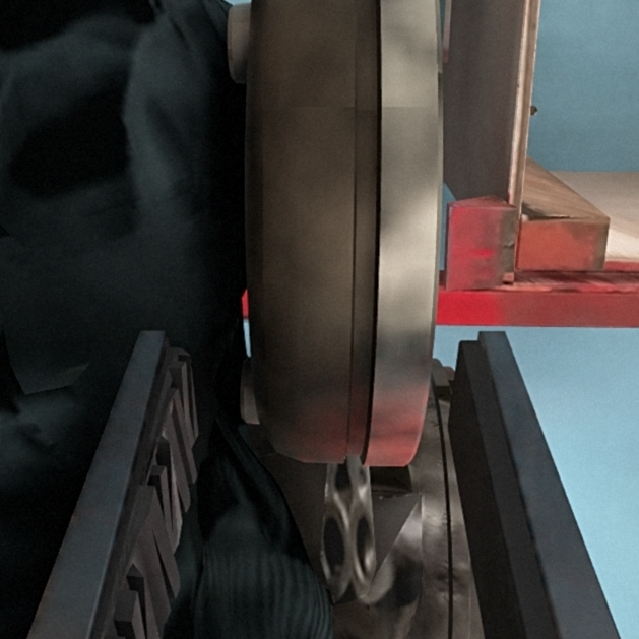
Q: Estimate the camera's range to the round metal cover @ x=302, y=47. (in m) A rough figure will do.
A: Somewhere near 0.11 m.
Q: Where along the depth axis is the surface at x=357, y=379, counting from the camera (m)? A rough figure will do.
A: About 0.13 m.
Q: How far are the surface at x=89, y=396 and the round metal cover @ x=302, y=47 from each other (m)? A rough figure will do.
A: Around 0.06 m, point to point.
